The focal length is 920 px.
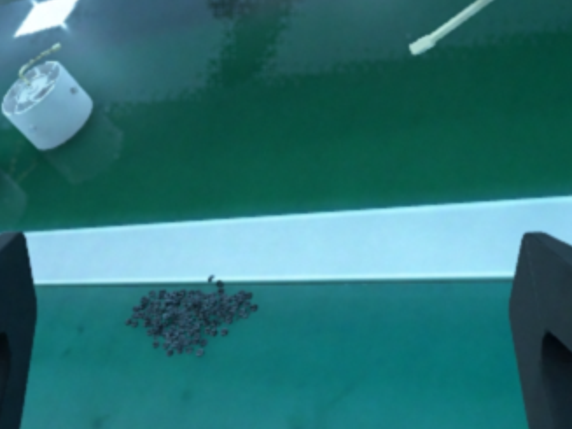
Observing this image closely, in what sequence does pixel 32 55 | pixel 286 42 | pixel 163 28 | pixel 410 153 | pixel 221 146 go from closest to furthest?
pixel 410 153 → pixel 221 146 → pixel 286 42 → pixel 163 28 → pixel 32 55

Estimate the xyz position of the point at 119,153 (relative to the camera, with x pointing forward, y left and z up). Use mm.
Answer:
(564, 103, 38)

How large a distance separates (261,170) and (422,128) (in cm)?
9.0

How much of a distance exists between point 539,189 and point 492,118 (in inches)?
2.13

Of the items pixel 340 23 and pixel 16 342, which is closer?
pixel 16 342

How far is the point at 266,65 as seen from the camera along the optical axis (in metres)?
0.545

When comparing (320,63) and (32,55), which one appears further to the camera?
(32,55)

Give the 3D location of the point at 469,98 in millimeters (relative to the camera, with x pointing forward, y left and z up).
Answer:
(437, -87, 54)

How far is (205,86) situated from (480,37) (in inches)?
7.01

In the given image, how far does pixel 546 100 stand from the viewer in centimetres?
41.2

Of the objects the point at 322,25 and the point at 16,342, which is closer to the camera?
the point at 16,342

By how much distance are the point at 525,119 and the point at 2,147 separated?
1.278 ft

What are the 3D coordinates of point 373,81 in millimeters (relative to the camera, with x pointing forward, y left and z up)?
(483, -46, 70)

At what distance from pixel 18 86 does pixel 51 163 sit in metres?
0.063

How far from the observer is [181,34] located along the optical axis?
624 millimetres

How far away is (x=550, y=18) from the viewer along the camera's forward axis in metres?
0.446

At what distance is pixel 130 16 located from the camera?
0.682 meters

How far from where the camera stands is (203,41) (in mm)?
602

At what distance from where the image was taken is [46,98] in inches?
23.10

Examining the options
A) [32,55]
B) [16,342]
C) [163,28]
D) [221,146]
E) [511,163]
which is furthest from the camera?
[32,55]

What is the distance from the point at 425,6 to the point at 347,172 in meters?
0.118

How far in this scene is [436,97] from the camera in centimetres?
45.0

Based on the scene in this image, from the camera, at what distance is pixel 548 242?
11.8 centimetres
